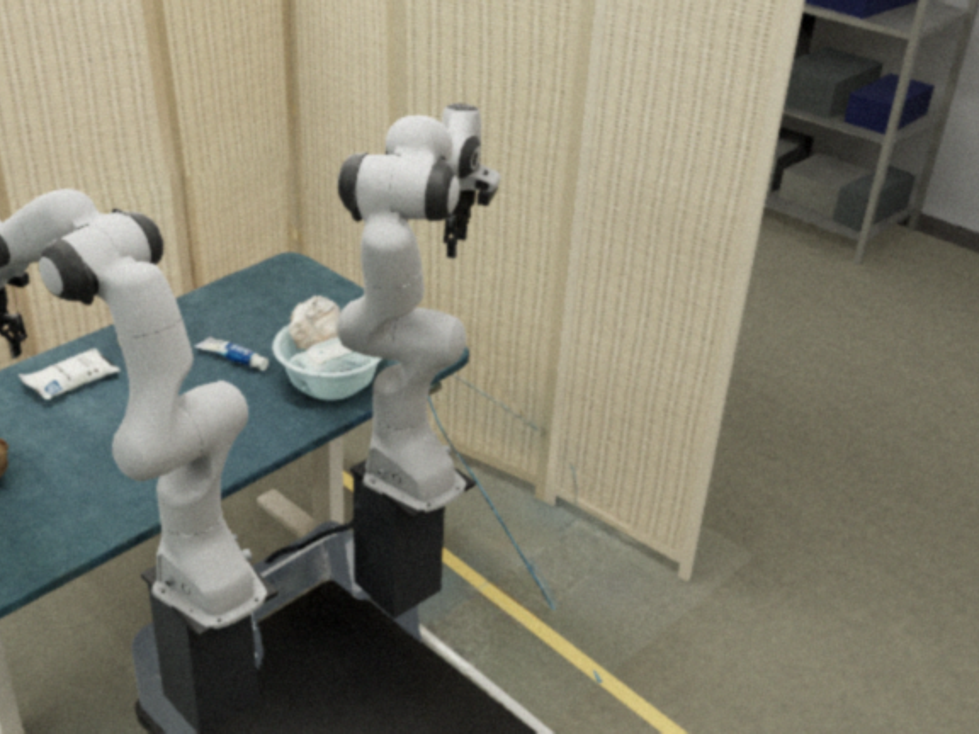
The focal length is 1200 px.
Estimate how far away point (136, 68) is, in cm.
316.4
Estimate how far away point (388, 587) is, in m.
2.61
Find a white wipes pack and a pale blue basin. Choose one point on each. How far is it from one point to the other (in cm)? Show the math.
White wipes pack: pixel (72, 367), depth ~ 277.0 cm
Pale blue basin: pixel (323, 383), depth ~ 268.5 cm
Offset across the image ~ 58.7 cm
Depth offset = 277.0 - 268.5 = 8.5 cm
Distance = sqrt(offset across the image**2 + depth offset**2) = sqrt(58.7**2 + 8.5**2) = 59.3 cm
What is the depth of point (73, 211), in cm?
202.3
